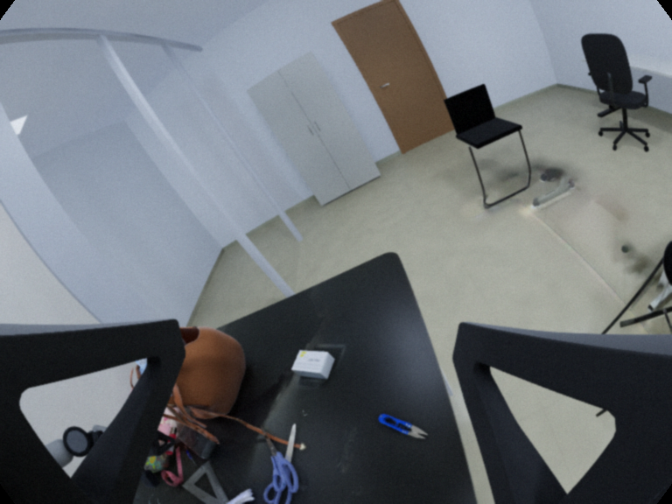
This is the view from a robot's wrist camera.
Q: Please report the distance between the lens and the translucent grey set square at 215,483. Measure in mm. Say it as you would aloud.
A: four hundred forty-nine millimetres
Q: Do you think the brown leather tote bag at 225,365 or point 621,391 is closer to the camera?
A: point 621,391
Q: Along the camera's depth axis, how much farther is point 447,364 than the blue thread snips at 383,416 in mm? Say it as you would aloud.
A: nine hundred fourteen millimetres
Q: How far into the scene is the periwinkle blue handled scissors at 284,478, counting from the camera in mm? Say it as you would aloud.
A: three hundred ninety-six millimetres
Q: Which object, point 414,276 or point 342,319, has more distance to the camera?
A: point 414,276
Q: What's the range from the camera to point 189,369 in mm? Say it as you would aloud.
A: four hundred sixty-seven millimetres
Q: is the camera less than 200 millimetres away from point 348,430
A: no
Q: Please estimate how far the brown leather tote bag at 225,365 lies from the periwinkle blue handled scissors at 284,478. Measure in mm. Say it as you would aloud.
A: two hundred eighty-three millimetres
